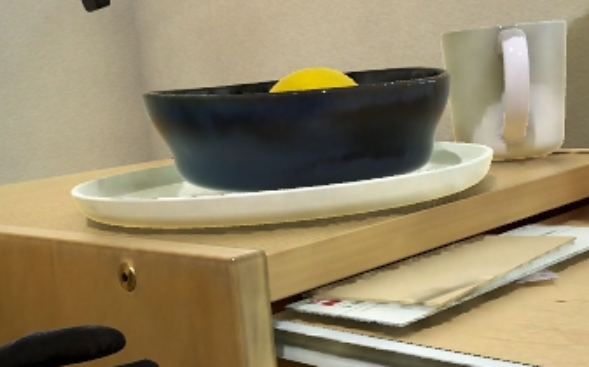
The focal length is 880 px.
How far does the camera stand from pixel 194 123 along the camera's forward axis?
463 millimetres

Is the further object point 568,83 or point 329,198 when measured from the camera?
point 568,83

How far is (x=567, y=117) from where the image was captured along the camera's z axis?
78.6cm

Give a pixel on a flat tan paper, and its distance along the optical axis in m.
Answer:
(413, 282), 0.413 m

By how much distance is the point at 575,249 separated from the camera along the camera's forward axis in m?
0.47

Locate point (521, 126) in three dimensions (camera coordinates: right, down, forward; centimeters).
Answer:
(15.6, -3.9, 60.2)

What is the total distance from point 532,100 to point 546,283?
0.22m

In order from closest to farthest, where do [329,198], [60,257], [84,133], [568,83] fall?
[329,198]
[60,257]
[568,83]
[84,133]

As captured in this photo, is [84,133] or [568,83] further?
[84,133]

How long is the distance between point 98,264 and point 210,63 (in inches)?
27.48

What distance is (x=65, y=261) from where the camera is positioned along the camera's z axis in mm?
471

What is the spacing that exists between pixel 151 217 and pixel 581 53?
0.47m

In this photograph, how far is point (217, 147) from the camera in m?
0.46

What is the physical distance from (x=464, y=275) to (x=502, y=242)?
0.266ft

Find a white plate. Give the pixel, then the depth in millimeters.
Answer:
(107, 203), 472 millimeters

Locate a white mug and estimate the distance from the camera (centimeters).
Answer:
(498,102), 62.0 centimeters

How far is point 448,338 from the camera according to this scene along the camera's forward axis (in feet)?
1.16

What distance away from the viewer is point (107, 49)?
1.19m

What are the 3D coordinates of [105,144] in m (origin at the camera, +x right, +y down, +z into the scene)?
(-0.253, -0.053, 1.185)

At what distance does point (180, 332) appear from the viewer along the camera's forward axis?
1.330 feet
